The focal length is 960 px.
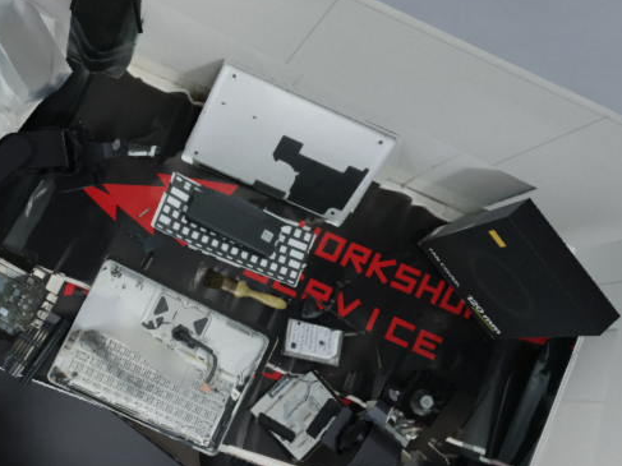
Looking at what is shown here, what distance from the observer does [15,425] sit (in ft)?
6.93

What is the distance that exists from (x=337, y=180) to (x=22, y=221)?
0.57 metres

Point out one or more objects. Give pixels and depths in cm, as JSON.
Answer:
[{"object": "black fan cover box", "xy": [528, 285], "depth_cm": 159.9}, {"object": "clear plastic bag", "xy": [17, 70], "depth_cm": 166.9}, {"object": "silver laptop chassis", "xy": [162, 381], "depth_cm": 170.1}, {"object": "silver laptop bottom cover", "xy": [275, 125], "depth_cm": 171.4}]

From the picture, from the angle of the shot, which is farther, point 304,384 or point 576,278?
point 304,384

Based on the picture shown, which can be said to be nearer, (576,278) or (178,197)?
(576,278)

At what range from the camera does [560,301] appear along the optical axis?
1.55m

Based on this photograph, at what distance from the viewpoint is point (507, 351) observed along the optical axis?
1.88 m

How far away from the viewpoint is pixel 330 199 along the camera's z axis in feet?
5.91

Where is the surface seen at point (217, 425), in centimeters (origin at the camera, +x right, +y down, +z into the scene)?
(-16.7, 34.5, 171.6)

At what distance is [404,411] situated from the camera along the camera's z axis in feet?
5.84

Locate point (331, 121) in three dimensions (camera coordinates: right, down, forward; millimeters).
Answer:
(36, -196, 1700)

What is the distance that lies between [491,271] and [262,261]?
415mm

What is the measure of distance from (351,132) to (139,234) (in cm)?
42.3

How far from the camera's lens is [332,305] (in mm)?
1803

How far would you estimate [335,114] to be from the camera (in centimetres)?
168.9

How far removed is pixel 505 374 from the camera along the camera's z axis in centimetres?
187.3

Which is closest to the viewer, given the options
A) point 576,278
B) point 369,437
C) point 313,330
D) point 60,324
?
point 369,437

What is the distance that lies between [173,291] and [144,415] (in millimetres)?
224
